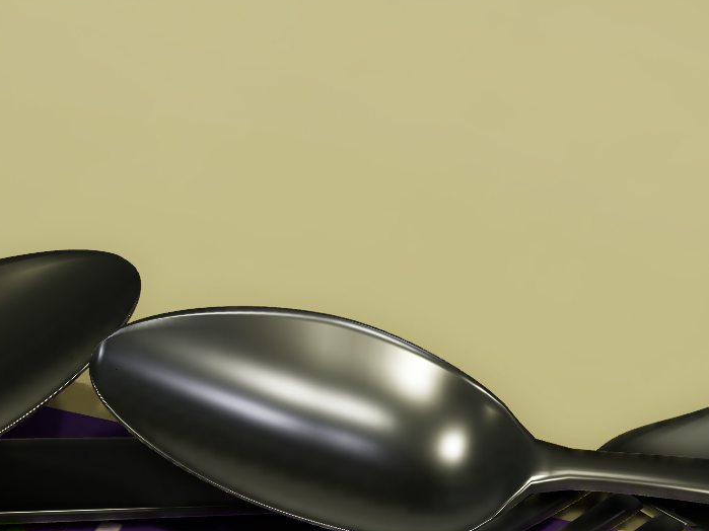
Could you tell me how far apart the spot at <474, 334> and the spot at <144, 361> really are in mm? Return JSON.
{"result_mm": 58}
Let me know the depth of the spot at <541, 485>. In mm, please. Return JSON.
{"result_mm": 368}
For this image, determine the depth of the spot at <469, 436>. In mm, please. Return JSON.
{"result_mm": 378}
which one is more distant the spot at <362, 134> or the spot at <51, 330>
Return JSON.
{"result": "spot at <362, 134>"}
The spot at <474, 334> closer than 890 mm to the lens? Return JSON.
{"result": true}
